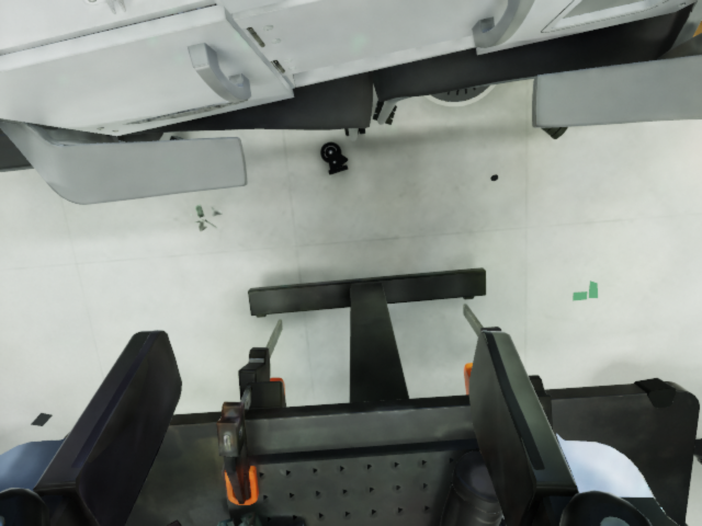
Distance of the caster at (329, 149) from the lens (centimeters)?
103.1 centimeters
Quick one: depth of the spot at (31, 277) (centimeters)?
114.9 centimeters
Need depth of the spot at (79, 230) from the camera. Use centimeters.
111.7 centimeters
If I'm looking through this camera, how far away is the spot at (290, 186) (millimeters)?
1079 millimeters
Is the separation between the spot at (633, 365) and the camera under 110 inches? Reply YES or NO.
YES
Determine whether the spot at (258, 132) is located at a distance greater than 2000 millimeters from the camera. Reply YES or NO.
NO
